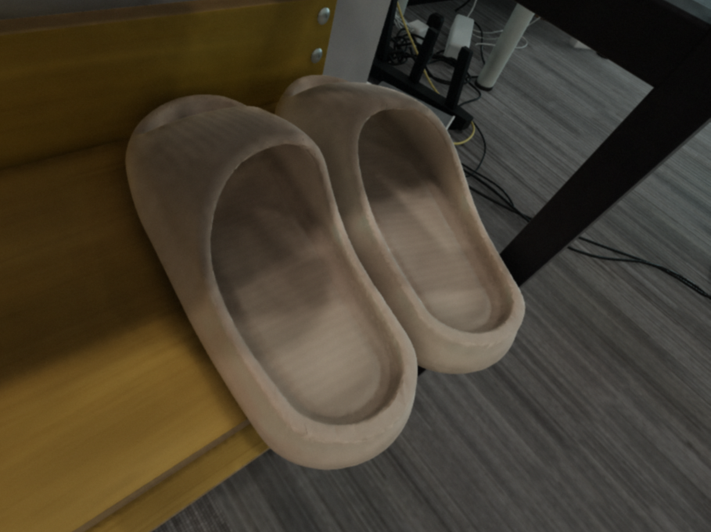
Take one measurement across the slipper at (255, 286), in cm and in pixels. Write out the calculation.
True size ≈ 10.2 cm
Edges: (189, 319), (349, 241)
Apparent size = √((349 − 189)² + (319 − 241)²) = 178 px
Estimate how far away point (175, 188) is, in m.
0.213
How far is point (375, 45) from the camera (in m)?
0.453
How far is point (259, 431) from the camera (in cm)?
19.2
